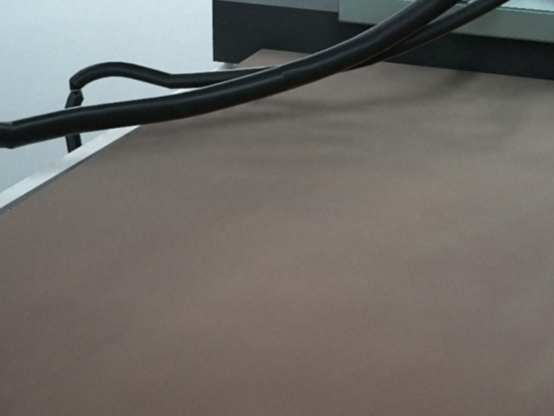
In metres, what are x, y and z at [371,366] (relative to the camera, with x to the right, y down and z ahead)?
(0.025, 0.042, 0.544)

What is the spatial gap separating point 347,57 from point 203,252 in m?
0.14

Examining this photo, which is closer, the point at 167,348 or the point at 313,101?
the point at 167,348

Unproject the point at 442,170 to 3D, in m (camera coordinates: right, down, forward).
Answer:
(0.056, -0.013, 0.695)

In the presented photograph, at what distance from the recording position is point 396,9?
2.624 ft

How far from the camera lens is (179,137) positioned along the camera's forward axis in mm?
730

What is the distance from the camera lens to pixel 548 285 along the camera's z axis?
597 millimetres

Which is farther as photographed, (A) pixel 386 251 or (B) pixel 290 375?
(A) pixel 386 251

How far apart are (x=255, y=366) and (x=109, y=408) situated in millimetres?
45

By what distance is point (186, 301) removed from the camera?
0.59 meters

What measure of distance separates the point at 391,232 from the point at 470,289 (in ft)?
0.17

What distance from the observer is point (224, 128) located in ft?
2.43

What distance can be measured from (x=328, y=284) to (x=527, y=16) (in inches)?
8.68

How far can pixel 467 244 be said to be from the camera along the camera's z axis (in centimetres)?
62.9

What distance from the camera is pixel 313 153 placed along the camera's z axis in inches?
28.04

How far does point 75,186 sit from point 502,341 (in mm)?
183

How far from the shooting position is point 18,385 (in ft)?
1.75

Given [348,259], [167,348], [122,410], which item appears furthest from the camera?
[348,259]

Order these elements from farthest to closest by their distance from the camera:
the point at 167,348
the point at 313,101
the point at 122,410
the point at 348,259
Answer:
the point at 313,101 > the point at 348,259 > the point at 167,348 > the point at 122,410

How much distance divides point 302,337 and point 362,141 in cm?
17.5

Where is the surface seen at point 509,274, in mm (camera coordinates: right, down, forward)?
(69, 20, 606)

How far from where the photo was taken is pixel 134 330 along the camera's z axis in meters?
0.57

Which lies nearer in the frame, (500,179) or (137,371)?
(137,371)
